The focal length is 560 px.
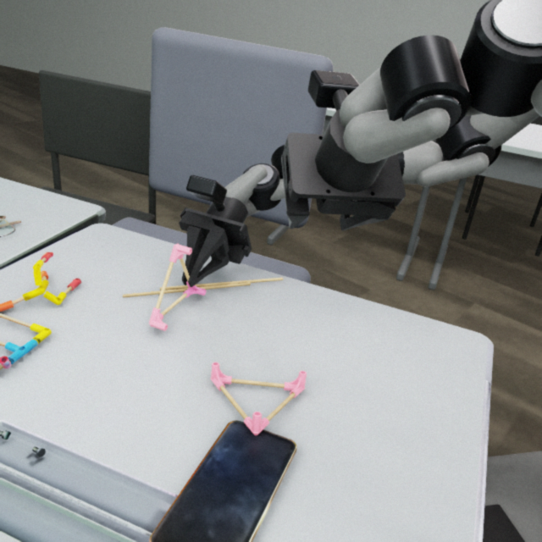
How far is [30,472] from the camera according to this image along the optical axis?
52.6 cm

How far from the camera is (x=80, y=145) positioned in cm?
167.2

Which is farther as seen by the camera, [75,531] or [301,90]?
[301,90]

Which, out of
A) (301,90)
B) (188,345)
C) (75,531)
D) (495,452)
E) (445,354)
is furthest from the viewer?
(495,452)

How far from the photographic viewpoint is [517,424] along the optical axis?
1594 mm

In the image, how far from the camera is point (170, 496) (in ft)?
1.695

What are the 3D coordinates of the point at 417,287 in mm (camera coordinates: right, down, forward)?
(585, 66, 2255)

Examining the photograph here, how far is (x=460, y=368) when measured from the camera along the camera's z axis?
0.738m

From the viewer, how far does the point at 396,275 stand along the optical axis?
2.280 metres

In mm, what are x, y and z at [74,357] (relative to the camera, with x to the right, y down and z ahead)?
(-233, 103, 669)

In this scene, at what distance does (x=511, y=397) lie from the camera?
1.700 metres

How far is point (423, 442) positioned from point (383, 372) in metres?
0.120

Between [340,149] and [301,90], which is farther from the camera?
[301,90]

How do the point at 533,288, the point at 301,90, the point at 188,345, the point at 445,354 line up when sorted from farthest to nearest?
the point at 533,288 → the point at 301,90 → the point at 445,354 → the point at 188,345

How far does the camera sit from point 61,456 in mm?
547

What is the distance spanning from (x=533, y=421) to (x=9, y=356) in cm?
147.0

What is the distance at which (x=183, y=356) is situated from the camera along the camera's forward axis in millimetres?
694

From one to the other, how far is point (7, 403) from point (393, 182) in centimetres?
45.2

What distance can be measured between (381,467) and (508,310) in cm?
179.3

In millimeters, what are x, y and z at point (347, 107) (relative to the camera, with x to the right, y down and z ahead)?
(60, -128, 442)

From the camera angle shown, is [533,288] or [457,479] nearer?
[457,479]

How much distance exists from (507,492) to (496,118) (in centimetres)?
73.9

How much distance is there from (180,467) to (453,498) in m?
0.266
